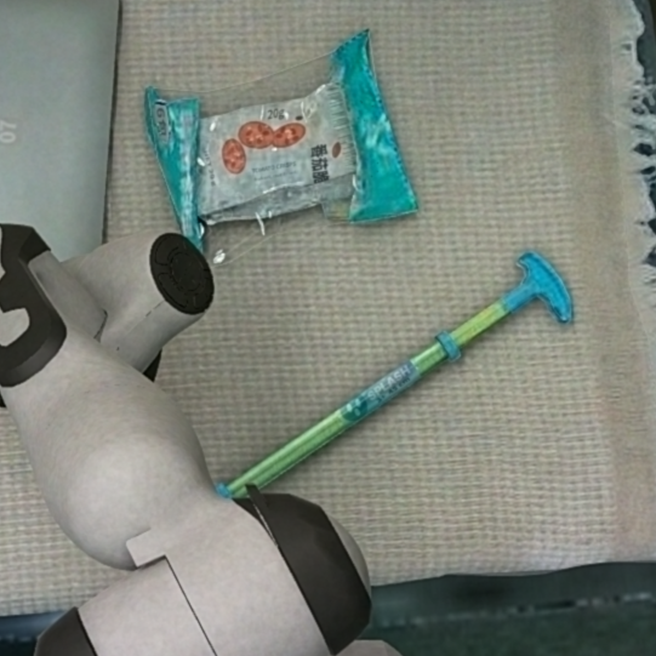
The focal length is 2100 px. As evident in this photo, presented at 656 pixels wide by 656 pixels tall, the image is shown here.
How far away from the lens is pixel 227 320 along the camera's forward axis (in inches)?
79.52

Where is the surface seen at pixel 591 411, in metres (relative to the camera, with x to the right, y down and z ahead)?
(0.254, 0.081, 2.019)

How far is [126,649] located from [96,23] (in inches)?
36.43

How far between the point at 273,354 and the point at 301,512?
71.5 centimetres

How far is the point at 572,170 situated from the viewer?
205.9 centimetres

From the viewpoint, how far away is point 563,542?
2.00 metres

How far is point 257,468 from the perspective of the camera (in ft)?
6.47

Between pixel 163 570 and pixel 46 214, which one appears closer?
pixel 163 570

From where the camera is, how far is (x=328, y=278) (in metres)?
2.03

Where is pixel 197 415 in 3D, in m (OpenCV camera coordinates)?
(-0.125, 0.083, 2.003)

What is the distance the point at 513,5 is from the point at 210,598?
97.7 centimetres

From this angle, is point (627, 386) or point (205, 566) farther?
point (627, 386)

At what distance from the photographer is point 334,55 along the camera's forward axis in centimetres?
204.0

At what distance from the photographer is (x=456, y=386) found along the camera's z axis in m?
2.02

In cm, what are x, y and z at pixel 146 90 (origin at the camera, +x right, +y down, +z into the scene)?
(-17.6, -23.0, 204.4)

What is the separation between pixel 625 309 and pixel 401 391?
0.23m

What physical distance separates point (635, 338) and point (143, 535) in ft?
2.75

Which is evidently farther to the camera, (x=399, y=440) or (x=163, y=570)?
(x=399, y=440)

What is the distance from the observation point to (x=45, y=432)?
1.40m

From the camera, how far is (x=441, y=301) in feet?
6.66

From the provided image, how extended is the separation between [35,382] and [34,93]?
660 mm
